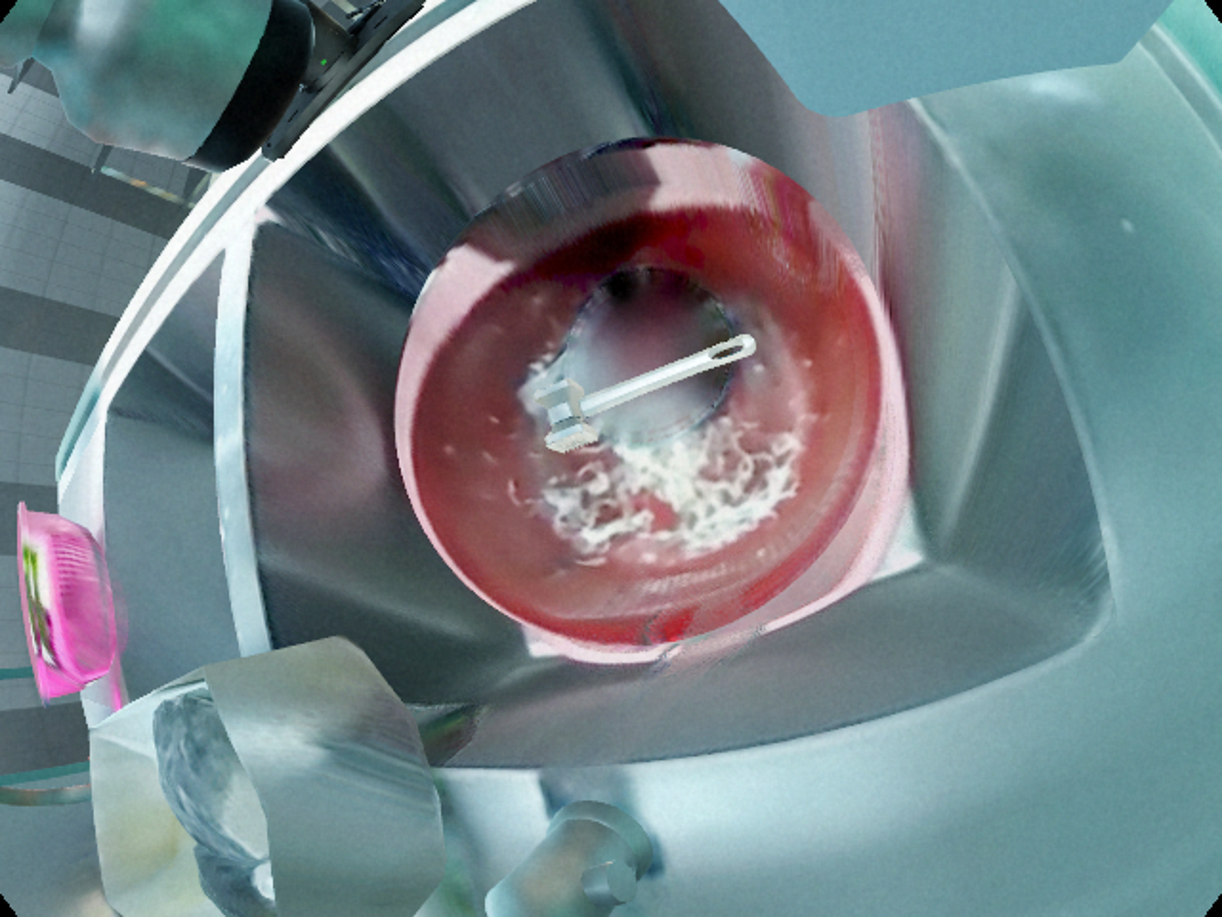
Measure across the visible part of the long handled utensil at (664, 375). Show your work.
Real size ≈ 21.9 cm
Edge pixels: (549, 422), (753, 340)
Apparent size = √((753 - 549)² + (422 - 340)²) = 220 px
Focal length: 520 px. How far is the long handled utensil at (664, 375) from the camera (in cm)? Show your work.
Depth = focal length × real size / apparent size = 520 × 21.9 / 220 = 51.8 cm
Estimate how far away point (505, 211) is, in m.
0.459
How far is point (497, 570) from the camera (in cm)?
44.6
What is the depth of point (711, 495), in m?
0.496
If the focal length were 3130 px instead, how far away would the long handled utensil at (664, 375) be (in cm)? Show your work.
Depth = focal length × real size / apparent size = 3130 × 21.9 / 220 = 311.6 cm
